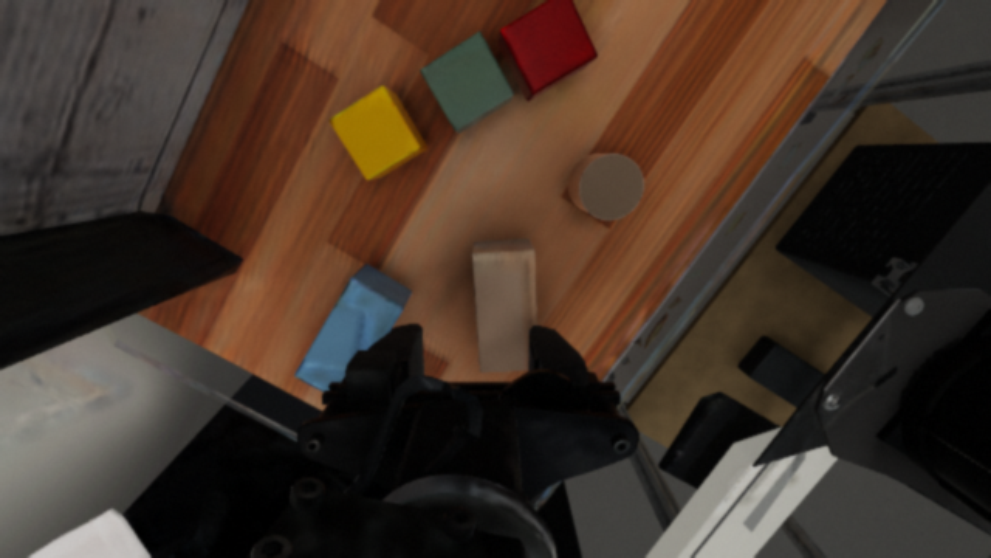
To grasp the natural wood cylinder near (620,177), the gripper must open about 0.035 m.
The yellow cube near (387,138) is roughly 0.032 m across.
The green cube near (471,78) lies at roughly 0.193 m from the camera.
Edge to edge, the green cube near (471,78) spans 0.030 m.
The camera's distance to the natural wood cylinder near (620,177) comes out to 0.203 m.
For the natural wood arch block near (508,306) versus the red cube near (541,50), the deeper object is the natural wood arch block.
